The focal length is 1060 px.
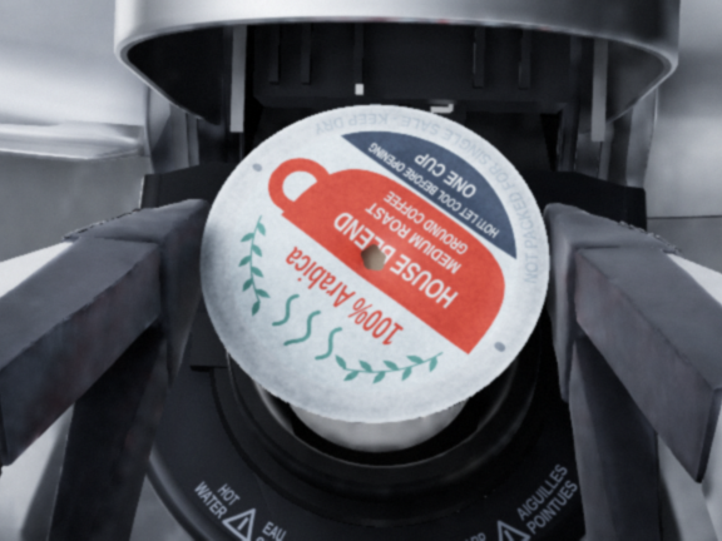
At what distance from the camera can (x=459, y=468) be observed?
0.174 meters

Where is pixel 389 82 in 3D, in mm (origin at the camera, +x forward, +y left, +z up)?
(237, -6, 42)

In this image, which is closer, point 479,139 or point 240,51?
point 479,139

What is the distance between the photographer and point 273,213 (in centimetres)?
15.7

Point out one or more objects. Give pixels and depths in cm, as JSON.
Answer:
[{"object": "white coffee capsule", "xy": [332, 304], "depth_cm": 15.1}]

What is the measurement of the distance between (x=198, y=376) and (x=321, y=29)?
8.8 cm

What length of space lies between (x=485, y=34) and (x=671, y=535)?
0.139m

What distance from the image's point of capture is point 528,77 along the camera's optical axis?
232 mm

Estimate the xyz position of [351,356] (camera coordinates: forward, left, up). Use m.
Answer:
(0.148, 0.001, -0.012)

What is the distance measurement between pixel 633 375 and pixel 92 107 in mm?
168

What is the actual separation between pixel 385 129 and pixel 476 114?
0.544ft

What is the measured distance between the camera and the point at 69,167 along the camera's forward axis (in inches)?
9.99

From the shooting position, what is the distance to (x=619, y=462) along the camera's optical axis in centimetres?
13.0

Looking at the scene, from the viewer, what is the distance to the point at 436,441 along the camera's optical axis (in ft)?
0.725

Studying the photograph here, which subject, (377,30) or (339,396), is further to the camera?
(377,30)

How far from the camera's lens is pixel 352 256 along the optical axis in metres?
0.155

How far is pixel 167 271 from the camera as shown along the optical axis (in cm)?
14.0

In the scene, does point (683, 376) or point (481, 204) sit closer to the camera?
point (683, 376)
